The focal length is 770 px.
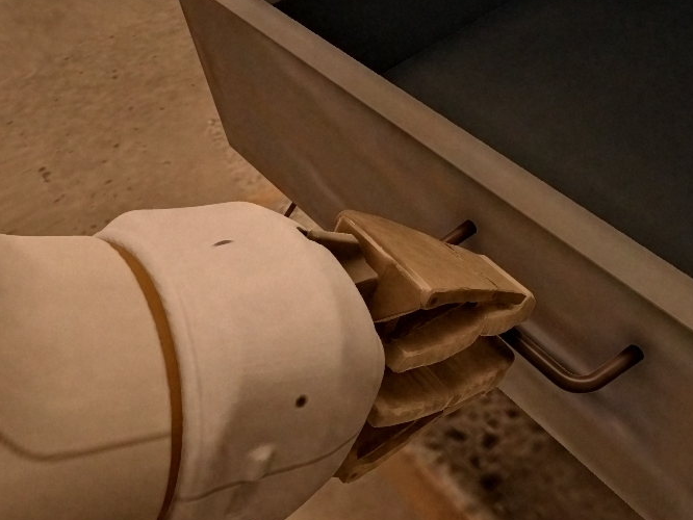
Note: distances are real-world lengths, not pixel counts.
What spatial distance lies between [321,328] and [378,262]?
0.133 ft

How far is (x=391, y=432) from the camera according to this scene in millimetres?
275

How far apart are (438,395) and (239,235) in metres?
0.103

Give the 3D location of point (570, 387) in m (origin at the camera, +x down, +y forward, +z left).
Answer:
(0.046, 0.278, -0.082)

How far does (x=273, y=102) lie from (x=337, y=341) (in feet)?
0.974

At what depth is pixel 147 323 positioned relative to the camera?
0.171 m

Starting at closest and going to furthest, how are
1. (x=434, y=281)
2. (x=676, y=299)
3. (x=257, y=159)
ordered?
1. (x=434, y=281)
2. (x=676, y=299)
3. (x=257, y=159)

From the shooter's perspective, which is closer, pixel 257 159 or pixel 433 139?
pixel 433 139

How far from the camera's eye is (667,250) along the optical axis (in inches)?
16.74

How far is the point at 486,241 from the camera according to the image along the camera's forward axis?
0.336 m

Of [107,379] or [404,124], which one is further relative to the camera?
[404,124]

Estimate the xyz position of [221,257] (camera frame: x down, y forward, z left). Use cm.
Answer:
(-0.1, 19.1, 3.1)

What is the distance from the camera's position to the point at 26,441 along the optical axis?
149mm

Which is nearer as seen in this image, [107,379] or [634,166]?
[107,379]

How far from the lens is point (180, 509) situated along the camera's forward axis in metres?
0.179

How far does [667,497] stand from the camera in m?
0.325

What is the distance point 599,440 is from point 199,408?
237 millimetres

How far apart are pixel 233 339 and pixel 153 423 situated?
2.5 cm

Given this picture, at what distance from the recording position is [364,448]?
0.876 feet

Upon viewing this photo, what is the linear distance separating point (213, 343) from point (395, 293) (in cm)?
6.9

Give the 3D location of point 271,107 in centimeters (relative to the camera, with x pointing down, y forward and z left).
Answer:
(-9.3, 47.0, 4.6)

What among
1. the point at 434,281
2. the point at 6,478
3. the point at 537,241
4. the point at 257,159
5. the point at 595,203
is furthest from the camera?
the point at 257,159

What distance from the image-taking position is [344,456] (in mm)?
220
